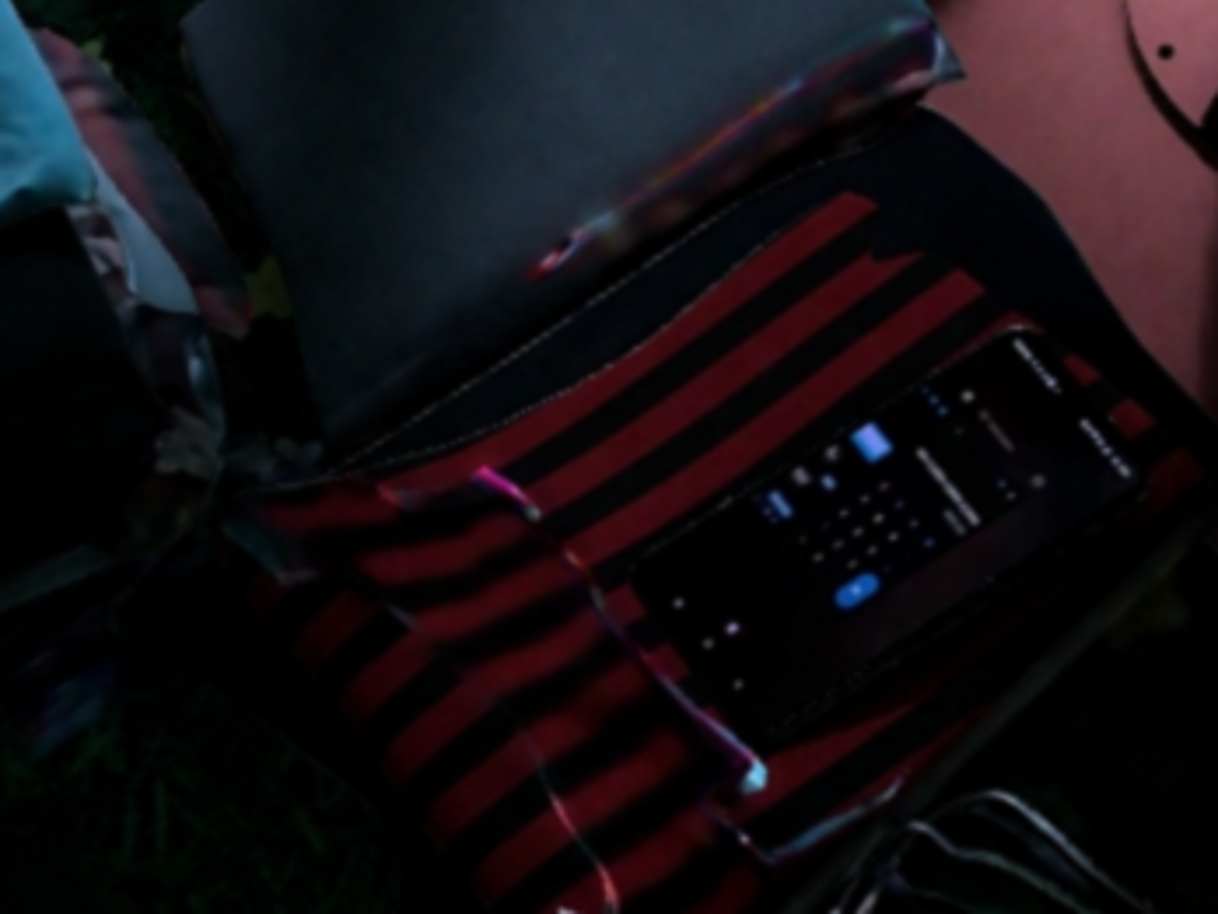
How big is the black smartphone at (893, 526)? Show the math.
Actual size ~ 16.7 cm
Edge pixels: (685, 664), (1093, 395)
Size in pixels = sqrt((1093 - 685)**2 + (664 - 395)**2) = 489 px
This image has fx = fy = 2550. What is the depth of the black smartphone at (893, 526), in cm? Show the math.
Distance from the camera = focal length * actual size / size in pixels = 2550 * 16.7 / 489 = 87.1 cm
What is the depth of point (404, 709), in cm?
80.7
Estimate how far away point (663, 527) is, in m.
0.856
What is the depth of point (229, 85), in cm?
96.8
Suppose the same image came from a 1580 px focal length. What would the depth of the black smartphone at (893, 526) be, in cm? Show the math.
Distance from the camera = focal length * actual size / size in pixels = 1580 * 16.7 / 489 = 54.0 cm
